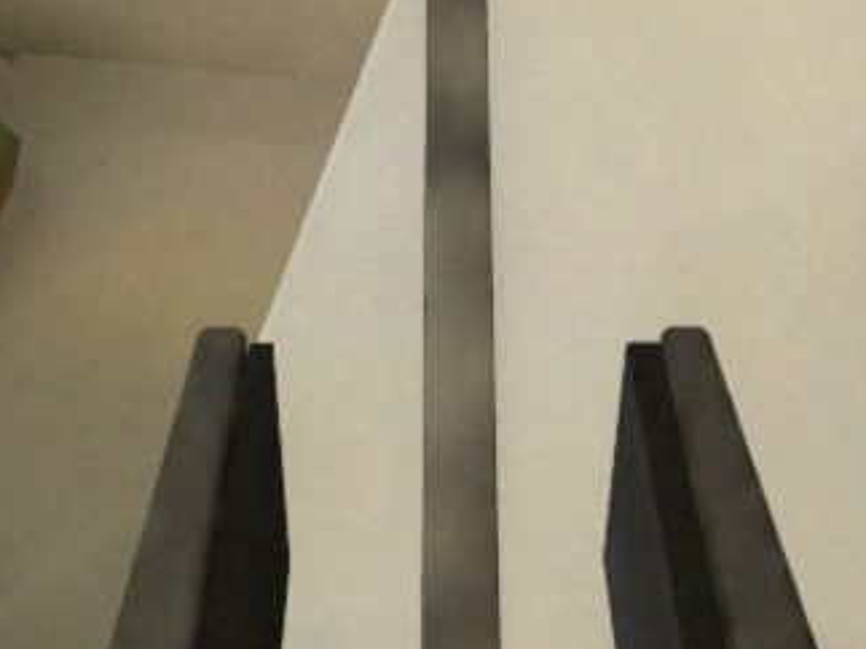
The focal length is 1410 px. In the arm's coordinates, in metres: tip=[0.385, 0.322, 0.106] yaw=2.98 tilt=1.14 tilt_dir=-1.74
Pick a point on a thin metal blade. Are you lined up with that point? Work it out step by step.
Thin metal blade: at (462, 500)
Where the gripper would land if lowered straight down: (446, 526)
Error right in the picture ≈ 0.002 m
Error up in the picture ≈ 0.002 m
Picture right, in the arm's axes = (cos(yaw), sin(yaw)) = (cos(2.98), sin(2.98)) = (-0.987, 0.161)
Picture up, in the arm's axes = (-sin(yaw), cos(yaw)) = (-0.161, -0.987)
Move = error right · picture right + error up · picture up = 0.002 · (-0.987, 0.161) + 0.002 · (-0.161, -0.987) = (-0.002, -0.002) m
Target = tip + move = (0.385, 0.322) + (-0.002, -0.002) = (0.383, 0.320) m
Distance to move = √((-0.002)² + (-0.002)²) = 0.003 m
Lined up (within 0.02 m)? 0.003 < 0.02, so yes
